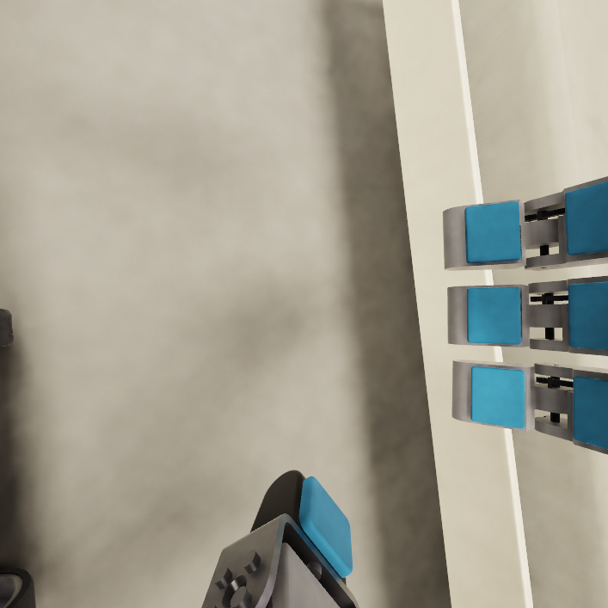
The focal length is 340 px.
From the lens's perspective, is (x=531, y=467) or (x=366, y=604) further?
(x=366, y=604)

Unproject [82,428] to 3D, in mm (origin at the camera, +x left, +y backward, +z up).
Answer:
(322, -493, -181)

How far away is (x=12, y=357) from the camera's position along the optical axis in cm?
47.0

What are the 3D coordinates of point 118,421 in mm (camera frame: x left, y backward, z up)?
(279, -510, -177)

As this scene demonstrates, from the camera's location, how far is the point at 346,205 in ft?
2.233

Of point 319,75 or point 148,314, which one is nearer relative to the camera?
point 148,314

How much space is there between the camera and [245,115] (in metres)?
0.617

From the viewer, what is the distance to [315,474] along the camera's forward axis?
616 mm

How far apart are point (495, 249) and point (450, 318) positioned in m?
0.033

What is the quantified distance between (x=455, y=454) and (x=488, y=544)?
92 mm

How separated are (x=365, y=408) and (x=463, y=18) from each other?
23.32 inches

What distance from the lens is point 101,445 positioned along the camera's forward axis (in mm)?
500

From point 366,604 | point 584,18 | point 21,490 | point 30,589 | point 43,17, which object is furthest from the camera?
point 366,604

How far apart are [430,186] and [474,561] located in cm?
43.7

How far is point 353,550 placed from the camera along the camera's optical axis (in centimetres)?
63.3

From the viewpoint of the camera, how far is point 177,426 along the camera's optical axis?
21.23 inches

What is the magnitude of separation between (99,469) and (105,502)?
49 millimetres

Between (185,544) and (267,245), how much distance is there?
0.505 metres

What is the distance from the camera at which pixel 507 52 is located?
1.017 feet

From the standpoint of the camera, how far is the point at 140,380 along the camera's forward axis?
1.722 feet

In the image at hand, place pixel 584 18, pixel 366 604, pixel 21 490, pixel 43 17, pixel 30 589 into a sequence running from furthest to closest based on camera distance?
1. pixel 366 604
2. pixel 43 17
3. pixel 21 490
4. pixel 30 589
5. pixel 584 18

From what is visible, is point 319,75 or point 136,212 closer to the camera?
point 136,212

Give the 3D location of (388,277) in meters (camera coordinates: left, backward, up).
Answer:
(-0.176, -0.705, 0.056)
